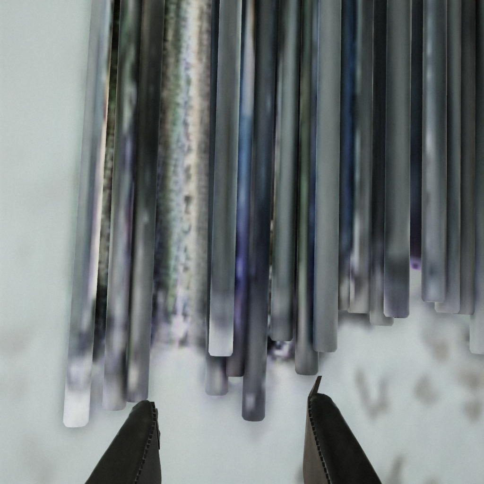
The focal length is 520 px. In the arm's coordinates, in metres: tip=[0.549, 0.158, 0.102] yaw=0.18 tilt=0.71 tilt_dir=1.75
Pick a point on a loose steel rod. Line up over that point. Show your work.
Loose steel rod: at (280, 332)
Going straight down, the gripper lands at: (237, 376)
Error right in the image: about 0.014 m
Error up in the image: about 0.014 m
Image right, in the arm's axes = (cos(yaw), sin(yaw)) = (cos(0.18), sin(0.18)) = (0.984, 0.179)
Image up, in the arm's axes = (-sin(yaw), cos(yaw)) = (-0.179, 0.984)
Move = error right * image right + error up * image up = 0.014 * (0.984, 0.179) + 0.014 * (-0.179, 0.984) = (0.011, 0.016) m
Target = tip + move = (0.549, 0.158) + (0.011, 0.016) = (0.560, 0.174) m
Distance to move = sqrt(0.011^2 + 0.016^2) = 0.019 m
Lined up already (within 0.02 m)? 0.019 < 0.02, so yes
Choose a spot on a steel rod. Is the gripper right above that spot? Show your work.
Steel rod: at (222, 323)
Going straight down, the gripper lands at: (237, 376)
Error right in the image: about -0.004 m
Error up in the image: about 0.016 m
Image right, in the arm's axes = (cos(yaw), sin(yaw)) = (cos(0.18), sin(0.18)) = (0.984, 0.179)
Image up, in the arm's axes = (-sin(yaw), cos(yaw)) = (-0.179, 0.984)
Move = error right * image right + error up * image up = -0.004 * (0.984, 0.179) + 0.016 * (-0.179, 0.984) = (-0.007, 0.015) m
Target = tip + move = (0.549, 0.158) + (-0.007, 0.015) = (0.542, 0.173) m
Distance to move = sqrt((-0.007)^2 + 0.015^2) = 0.017 m
Lined up (within 0.02 m)? 0.017 < 0.02, so yes
